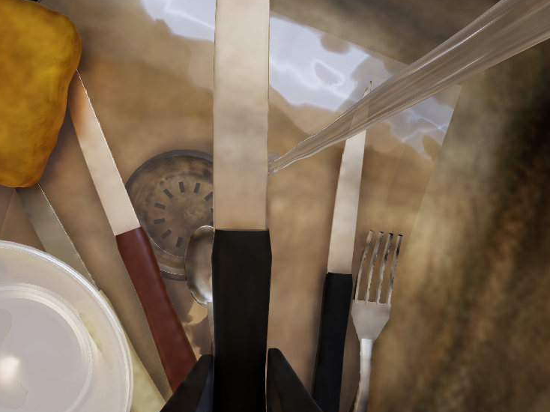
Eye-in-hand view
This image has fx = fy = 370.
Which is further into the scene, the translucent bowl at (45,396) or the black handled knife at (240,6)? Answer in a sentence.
The translucent bowl sits farther back.
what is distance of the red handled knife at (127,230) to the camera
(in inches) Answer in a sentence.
Its depth is about 7.4in.
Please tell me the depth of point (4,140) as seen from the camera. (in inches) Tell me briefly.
6.3in or so.
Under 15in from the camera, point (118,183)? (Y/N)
Y
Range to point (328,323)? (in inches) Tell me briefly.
7.7in from the camera.
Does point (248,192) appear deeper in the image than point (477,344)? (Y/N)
N
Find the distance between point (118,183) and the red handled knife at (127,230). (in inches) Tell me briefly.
Best guess: 1.0in.
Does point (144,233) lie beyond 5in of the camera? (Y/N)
Y
